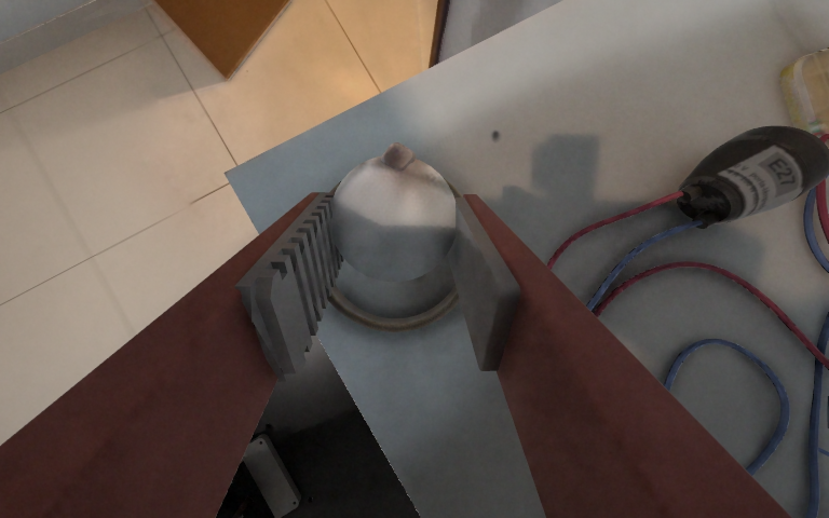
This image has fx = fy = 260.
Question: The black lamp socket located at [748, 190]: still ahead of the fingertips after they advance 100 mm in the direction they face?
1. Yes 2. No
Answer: 2

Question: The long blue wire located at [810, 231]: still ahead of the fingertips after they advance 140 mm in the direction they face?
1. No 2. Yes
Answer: 1

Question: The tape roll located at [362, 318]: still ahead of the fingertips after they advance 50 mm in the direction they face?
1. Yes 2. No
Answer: 2

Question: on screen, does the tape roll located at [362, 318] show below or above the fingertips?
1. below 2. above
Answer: 1

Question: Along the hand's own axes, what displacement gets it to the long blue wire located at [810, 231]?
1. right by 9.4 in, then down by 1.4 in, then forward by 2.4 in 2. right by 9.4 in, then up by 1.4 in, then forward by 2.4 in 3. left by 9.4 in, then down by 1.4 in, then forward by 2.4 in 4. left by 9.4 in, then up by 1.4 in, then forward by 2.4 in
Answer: 1

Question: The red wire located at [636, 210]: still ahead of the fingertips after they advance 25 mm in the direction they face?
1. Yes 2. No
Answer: 1

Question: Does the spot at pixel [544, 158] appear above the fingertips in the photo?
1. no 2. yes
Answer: 2

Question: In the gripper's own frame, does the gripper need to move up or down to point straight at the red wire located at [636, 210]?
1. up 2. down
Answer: 2

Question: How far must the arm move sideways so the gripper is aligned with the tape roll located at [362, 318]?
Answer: left by 0.7 in

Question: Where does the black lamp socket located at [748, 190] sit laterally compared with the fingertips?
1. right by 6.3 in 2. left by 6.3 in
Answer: 1

